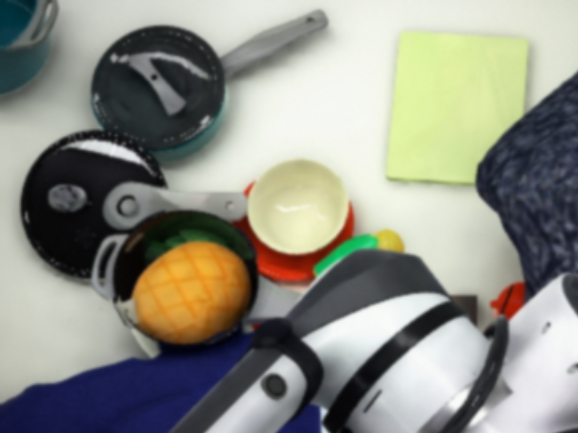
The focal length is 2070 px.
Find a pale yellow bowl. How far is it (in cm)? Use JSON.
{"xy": [287, 190], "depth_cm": 170.3}
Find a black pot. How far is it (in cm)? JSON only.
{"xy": [264, 295], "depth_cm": 159.9}
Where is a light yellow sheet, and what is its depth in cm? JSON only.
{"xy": [468, 74], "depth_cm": 173.9}
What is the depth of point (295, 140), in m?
1.731
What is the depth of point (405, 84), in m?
1.738
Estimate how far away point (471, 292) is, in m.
1.678
